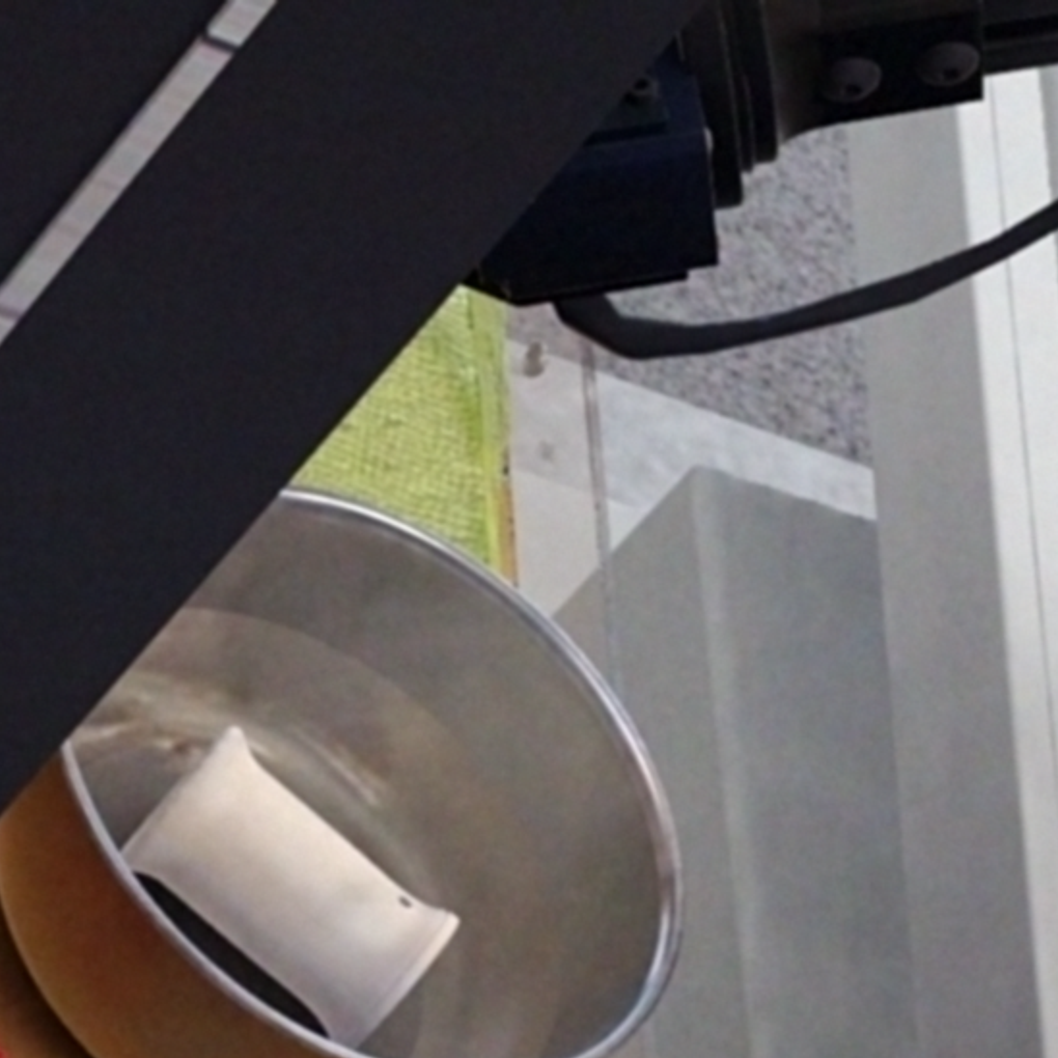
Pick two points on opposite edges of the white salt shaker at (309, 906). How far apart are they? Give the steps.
Real size ≈ 5.1 cm
Endpoints: (172, 788), (407, 990)
Apparent size = sqrt((407 - 172)^2 + (990 - 788)^2) = 310 px
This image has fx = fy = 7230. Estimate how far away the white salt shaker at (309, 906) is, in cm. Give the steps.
Depth = focal length * real size / apparent size = 7230 * 5.1 / 310 = 118.9 cm
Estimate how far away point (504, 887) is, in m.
1.241
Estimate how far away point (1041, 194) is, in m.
1.454
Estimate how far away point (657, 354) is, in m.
1.060
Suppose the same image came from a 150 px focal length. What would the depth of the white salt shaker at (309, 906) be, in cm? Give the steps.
Depth = focal length * real size / apparent size = 150 * 5.1 / 310 = 2.5 cm
